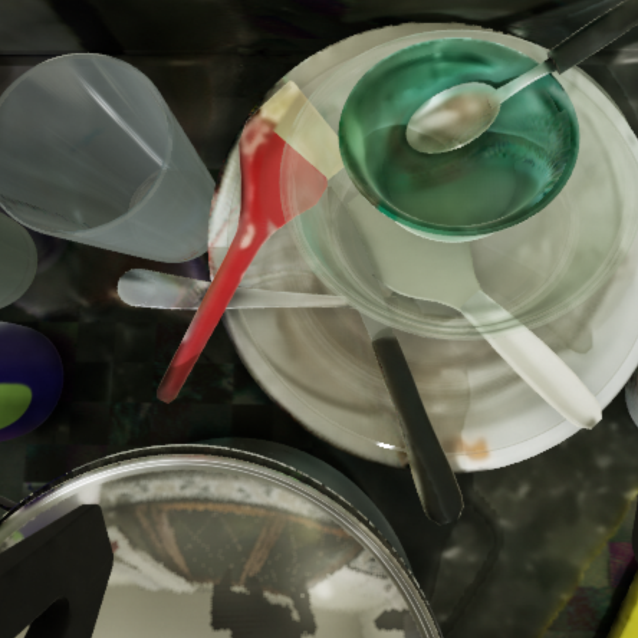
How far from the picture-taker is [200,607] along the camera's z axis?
8.96 inches

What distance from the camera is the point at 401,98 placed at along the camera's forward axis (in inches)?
12.25

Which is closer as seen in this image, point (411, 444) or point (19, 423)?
point (411, 444)

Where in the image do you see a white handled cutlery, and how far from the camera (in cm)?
[548, 368], 28.8 cm

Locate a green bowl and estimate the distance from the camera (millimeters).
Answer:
[430,188], 316 millimeters

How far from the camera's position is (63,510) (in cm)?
25.4

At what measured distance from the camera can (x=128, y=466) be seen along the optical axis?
0.255 meters

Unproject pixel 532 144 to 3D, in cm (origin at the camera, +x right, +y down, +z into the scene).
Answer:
(11.7, -9.6, 29.8)

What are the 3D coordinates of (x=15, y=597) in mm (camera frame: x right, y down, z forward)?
(-41, 38, 85)

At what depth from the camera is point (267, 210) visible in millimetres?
304

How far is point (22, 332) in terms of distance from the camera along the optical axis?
0.360 m

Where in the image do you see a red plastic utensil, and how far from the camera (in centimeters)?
(262, 210), 30.2 centimeters

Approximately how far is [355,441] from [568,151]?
0.614 ft

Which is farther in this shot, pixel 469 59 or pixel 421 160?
pixel 421 160

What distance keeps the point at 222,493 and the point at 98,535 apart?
0.143 meters

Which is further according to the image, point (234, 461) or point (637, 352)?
point (637, 352)

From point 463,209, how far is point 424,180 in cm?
2.9

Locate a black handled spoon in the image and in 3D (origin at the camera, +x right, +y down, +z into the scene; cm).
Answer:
(449, 127), at (7.5, -11.0, 31.5)

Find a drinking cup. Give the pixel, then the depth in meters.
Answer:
(122, 171), 0.358 meters

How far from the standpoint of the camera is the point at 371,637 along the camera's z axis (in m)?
0.233

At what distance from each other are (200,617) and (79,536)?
5.75 inches

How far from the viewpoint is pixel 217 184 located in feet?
1.083
